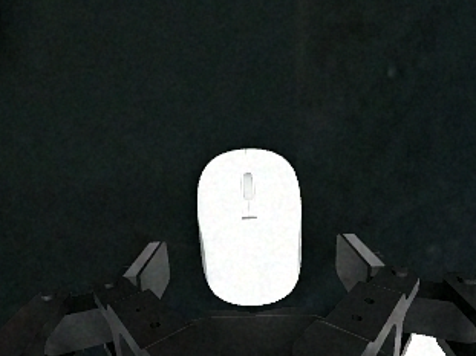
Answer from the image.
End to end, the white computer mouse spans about 94 millimetres.
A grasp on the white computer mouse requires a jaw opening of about 56 millimetres.
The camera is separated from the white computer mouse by 158 millimetres.
